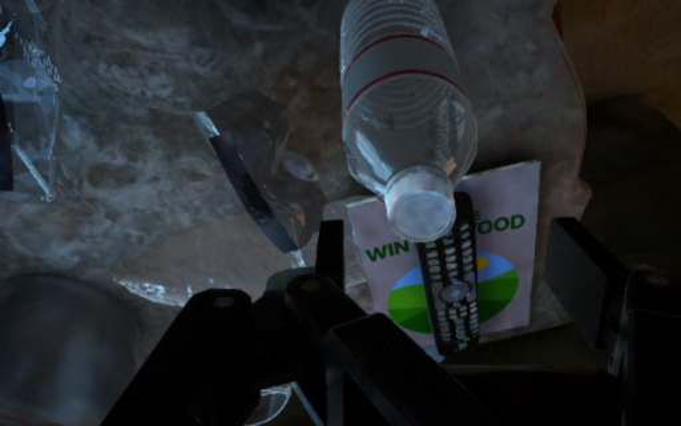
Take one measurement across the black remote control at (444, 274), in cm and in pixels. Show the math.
Real span ~ 4.9 cm
Endpoints: (421, 276), (477, 272)
Span in the image = sqrt((477 - 421)**2 + (276 - 272)**2) = 56 px
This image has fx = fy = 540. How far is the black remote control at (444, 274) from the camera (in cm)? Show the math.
Depth = focal length * real span / span in the image = 540 * 4.9 / 56 = 47.2 cm
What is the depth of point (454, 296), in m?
0.477
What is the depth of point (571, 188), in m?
0.454
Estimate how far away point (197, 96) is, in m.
0.397
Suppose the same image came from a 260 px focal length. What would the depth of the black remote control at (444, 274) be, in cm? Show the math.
Depth = focal length * real span / span in the image = 260 * 4.9 / 56 = 22.8 cm
